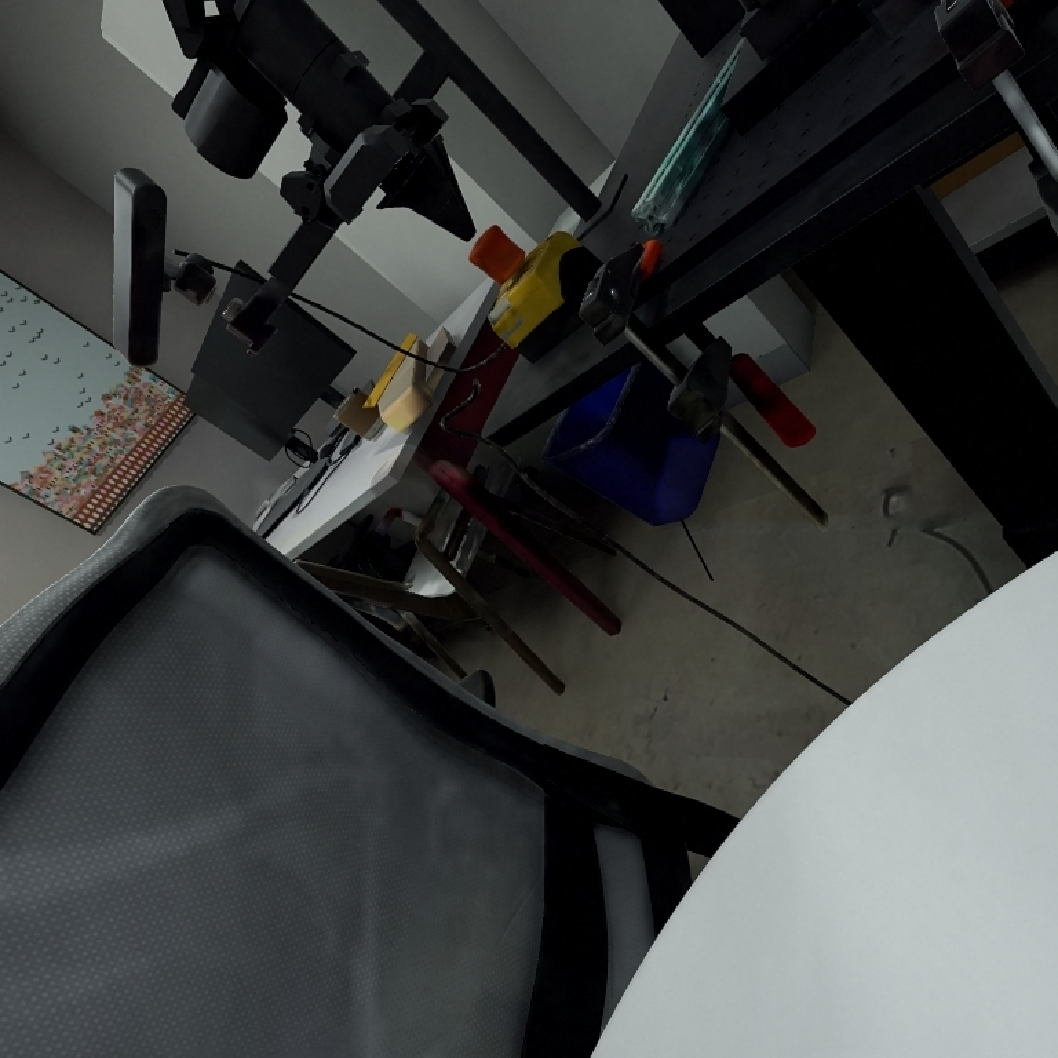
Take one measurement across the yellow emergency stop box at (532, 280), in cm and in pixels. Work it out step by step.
Real size ≈ 10.9 cm
Opposite edges: (484, 232), (579, 327)
Apparent size = sqrt((579 - 484)^2 + (327 - 232)^2) = 134 px
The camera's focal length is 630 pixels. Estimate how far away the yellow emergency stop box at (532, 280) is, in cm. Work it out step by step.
Distance from the camera = focal length * real size / apparent size = 630 * 10.9 / 134 = 51.2 cm
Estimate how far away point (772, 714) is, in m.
1.133
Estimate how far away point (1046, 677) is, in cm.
22.3
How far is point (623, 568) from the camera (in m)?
1.753
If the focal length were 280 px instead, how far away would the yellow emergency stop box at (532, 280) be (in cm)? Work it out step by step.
Distance from the camera = focal length * real size / apparent size = 280 * 10.9 / 134 = 22.8 cm
